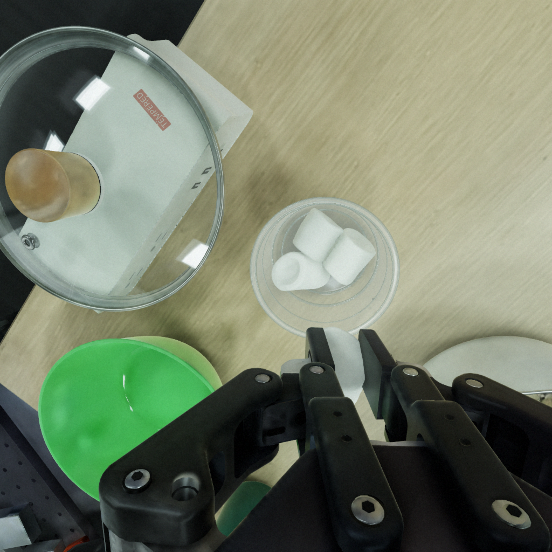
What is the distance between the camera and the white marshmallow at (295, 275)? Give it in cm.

25.9cm from the camera.

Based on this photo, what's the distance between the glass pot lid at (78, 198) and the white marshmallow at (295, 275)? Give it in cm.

14.1cm

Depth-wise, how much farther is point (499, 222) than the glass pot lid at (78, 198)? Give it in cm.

Roughly 7.4cm.

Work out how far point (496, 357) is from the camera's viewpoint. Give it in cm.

Point (496, 357) sits about 25.0cm away.

